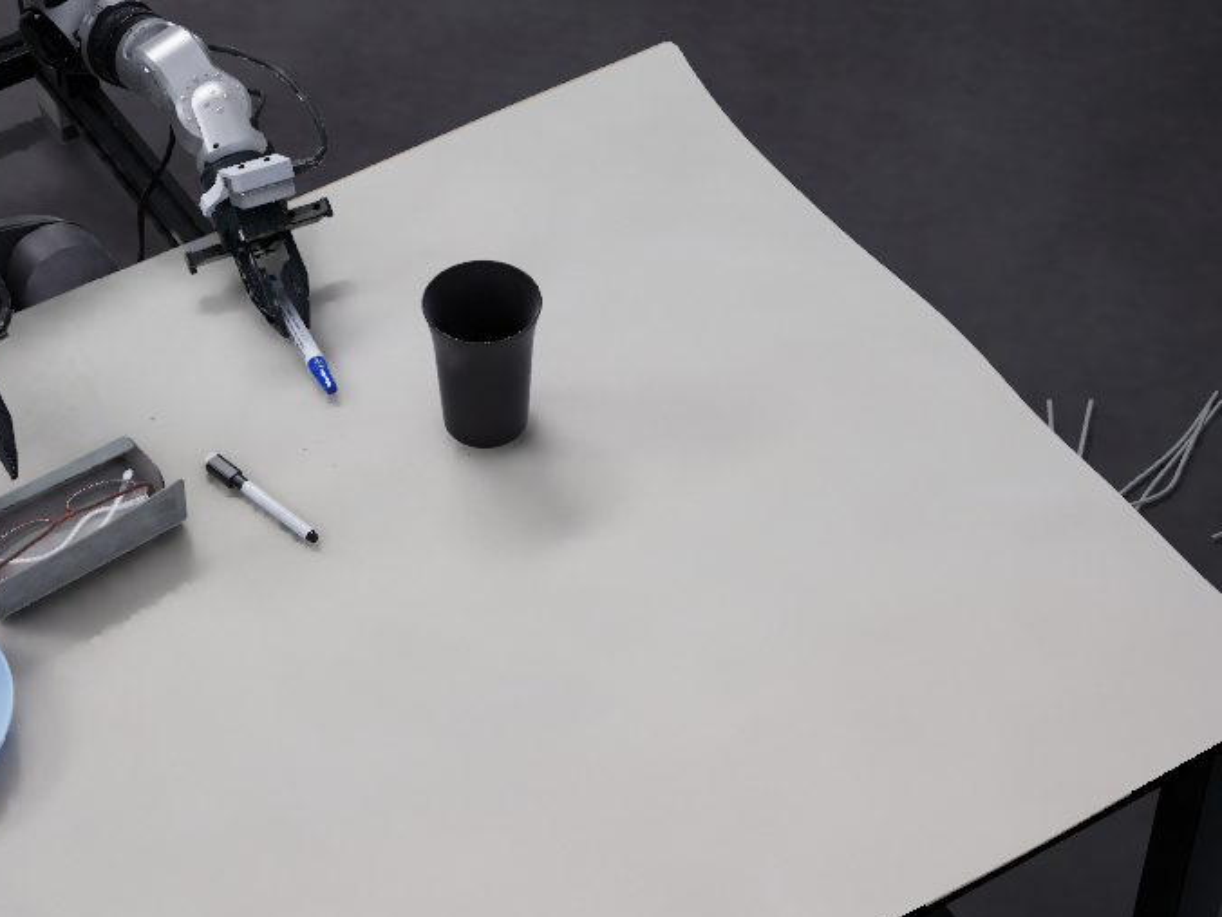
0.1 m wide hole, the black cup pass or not Yes
